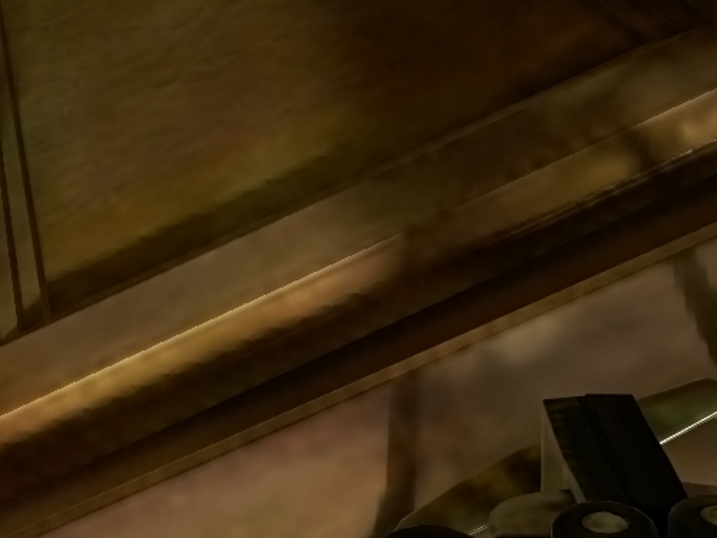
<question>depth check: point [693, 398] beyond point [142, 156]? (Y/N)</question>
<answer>N</answer>
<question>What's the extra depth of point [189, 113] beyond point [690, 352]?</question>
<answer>16.8 cm</answer>
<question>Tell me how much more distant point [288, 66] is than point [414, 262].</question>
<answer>10.6 cm</answer>
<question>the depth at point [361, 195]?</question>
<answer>32.2 cm</answer>
